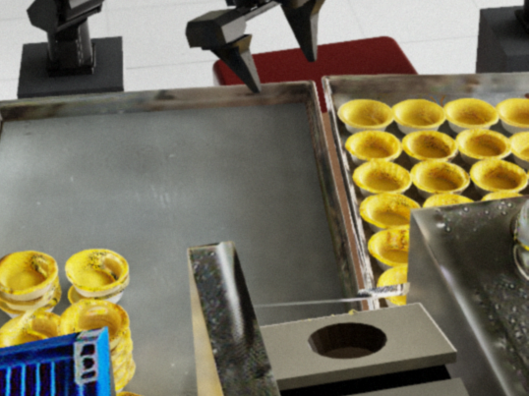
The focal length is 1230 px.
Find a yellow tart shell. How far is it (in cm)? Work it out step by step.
Position in the image: (361, 152)
Opposite edges: (348, 150), (401, 144)
Size in the image = sqrt((401 - 348)^2 + (150 - 144)^2) = 53 px
True size ≈ 6.3 cm
Distance from the camera = focal length * true size / size in the image = 1230 * 6.3 / 53 = 146.2 cm
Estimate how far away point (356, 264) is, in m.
1.261
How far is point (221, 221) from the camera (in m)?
1.327
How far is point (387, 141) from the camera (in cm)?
140.8
